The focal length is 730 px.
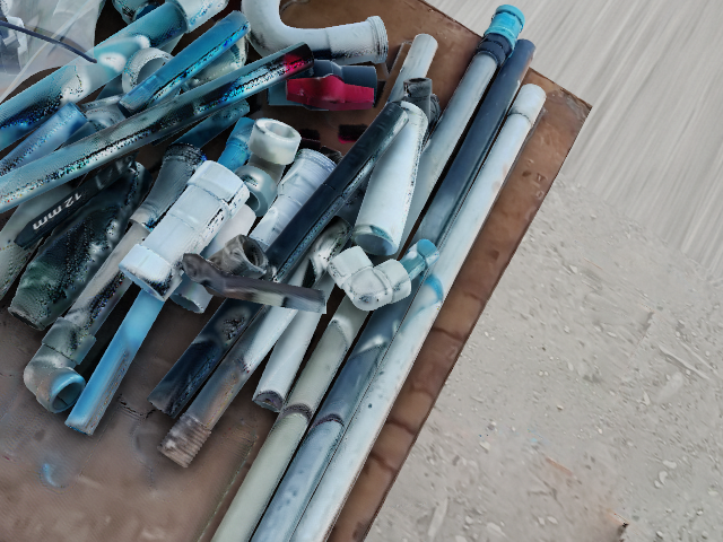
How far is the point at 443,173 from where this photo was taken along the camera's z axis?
0.631m

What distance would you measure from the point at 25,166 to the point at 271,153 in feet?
0.568

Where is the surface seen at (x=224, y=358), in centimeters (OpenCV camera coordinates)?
(-10.1, 6.4, 53.7)

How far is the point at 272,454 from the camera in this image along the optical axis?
501mm

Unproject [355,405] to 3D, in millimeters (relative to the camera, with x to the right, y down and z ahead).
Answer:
(-4, 97, 528)

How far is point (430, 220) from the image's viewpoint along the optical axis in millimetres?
598

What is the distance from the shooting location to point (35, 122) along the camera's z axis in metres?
0.536

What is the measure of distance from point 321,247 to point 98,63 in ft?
0.715

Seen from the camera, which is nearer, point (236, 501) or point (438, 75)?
point (236, 501)

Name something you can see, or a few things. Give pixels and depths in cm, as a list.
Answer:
- white pvc elbow (354, 262): 53.1 cm
- long pale greenish pipe (297, 420): 51.2 cm
- long white pipe (319, 516): 49.4 cm
- long dark gray pipe (381, 332): 54.9 cm

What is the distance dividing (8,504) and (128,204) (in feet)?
0.709

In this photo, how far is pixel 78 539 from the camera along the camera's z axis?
0.476m

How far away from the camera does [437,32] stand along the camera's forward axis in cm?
68.7

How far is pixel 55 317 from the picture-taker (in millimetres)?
506

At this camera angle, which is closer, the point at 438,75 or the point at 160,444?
the point at 160,444

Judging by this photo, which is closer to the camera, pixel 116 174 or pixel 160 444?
pixel 160 444

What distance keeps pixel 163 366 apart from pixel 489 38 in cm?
40.3

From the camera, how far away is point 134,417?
0.510 m
